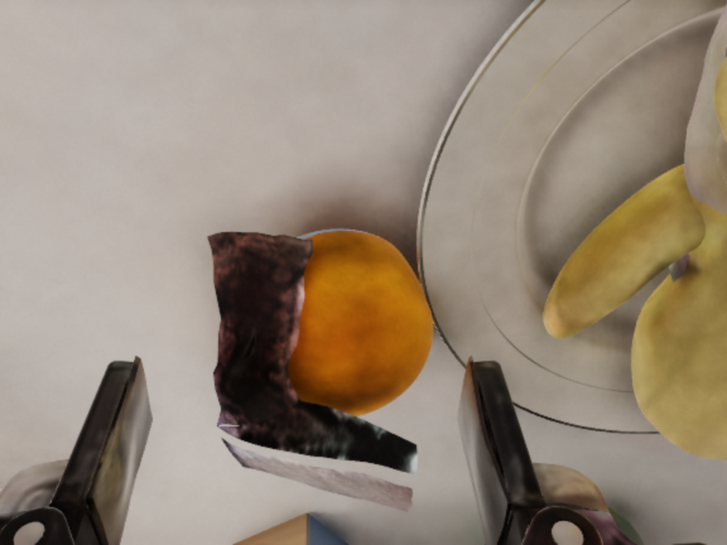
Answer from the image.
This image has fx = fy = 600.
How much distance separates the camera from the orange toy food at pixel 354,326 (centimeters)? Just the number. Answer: 14.2
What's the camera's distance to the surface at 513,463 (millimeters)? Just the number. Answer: 114
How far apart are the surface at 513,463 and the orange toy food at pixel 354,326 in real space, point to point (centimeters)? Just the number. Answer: 4.7
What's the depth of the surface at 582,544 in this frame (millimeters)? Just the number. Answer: 100
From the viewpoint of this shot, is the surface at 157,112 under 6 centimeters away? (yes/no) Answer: no
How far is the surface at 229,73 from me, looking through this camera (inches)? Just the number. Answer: 5.8
